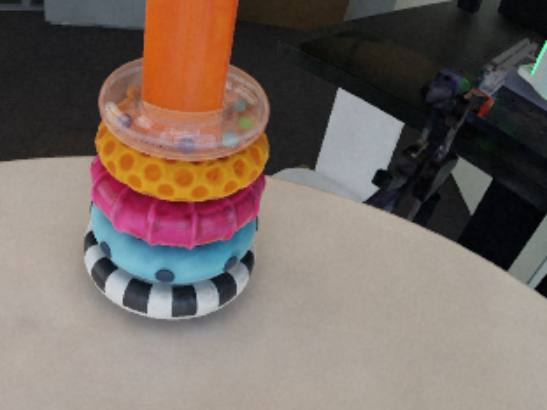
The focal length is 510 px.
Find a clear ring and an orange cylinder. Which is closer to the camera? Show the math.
Clear ring: at (237, 120), depth ≈ 21.6 cm
Orange cylinder: at (190, 4), depth ≈ 18.6 cm
Depths: 18.6 < 21.6
Closer to the camera: orange cylinder
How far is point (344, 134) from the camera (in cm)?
135.6
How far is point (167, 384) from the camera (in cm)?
25.9
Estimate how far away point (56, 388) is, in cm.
24.9
